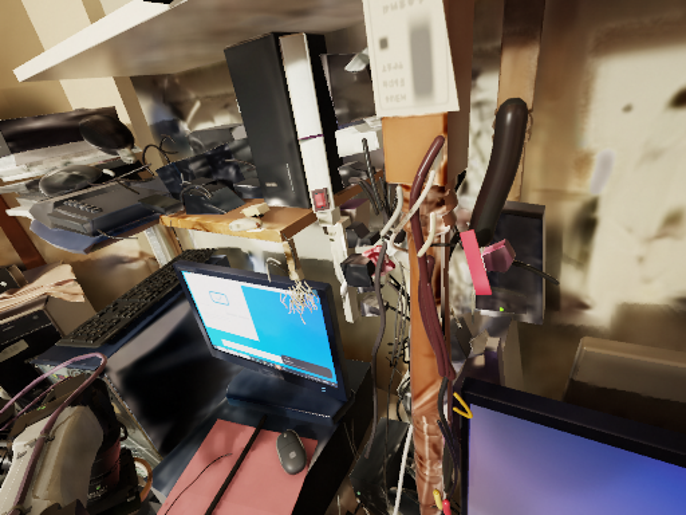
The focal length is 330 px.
> Does the pink mouse mat at 259,495 appear closer to the camera than point 69,262 in this picture? Return a boolean.
true
> Kindly provide the distance between point 436,243 and the pink mouse mat at 259,495. I need it in inches. Number only.
25.1
> Estimate depth: the black keyboard at 94,337. I need it in inches. Number only.
27.3
> Which one's further back, point 86,48 or point 436,243?
point 86,48
